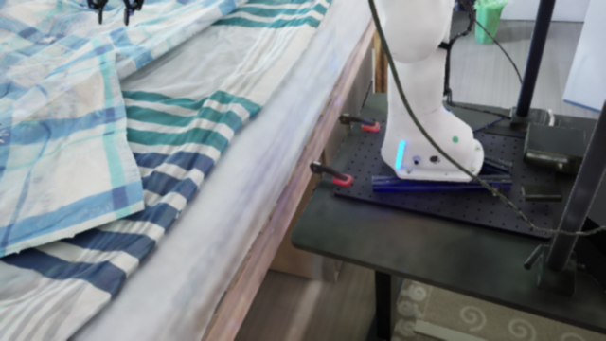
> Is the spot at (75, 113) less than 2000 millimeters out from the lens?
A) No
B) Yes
B
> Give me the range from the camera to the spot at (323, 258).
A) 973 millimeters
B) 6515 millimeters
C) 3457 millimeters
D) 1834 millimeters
D
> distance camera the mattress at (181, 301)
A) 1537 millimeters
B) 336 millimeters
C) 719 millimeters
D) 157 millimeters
C
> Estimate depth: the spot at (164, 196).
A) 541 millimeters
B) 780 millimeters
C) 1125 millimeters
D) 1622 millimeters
B
